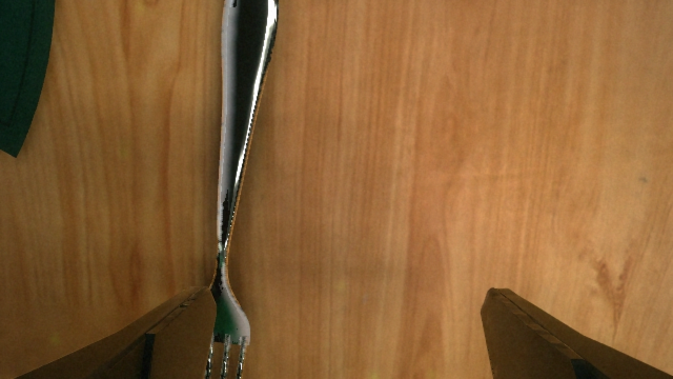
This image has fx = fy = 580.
is the silver fork seen at (239, 33) left of the jaws
Reply YES or NO. -> YES
how much further forward from the fingertips to the spot at pixel (322, 15)
Tell me briefly. -> Approx. 3.2 in.
In gripper-forward terms, how far away is the silver fork seen at (239, 33) from the tips? Tell me briefly. -> Approx. 2.9 in.
For the next grasp on the spot at pixel (273, 159), shift left or shift right? Tell me briefly. -> That's left.
gripper has to go left to reach the spot at pixel (33, 144)? Reply YES or NO. -> YES
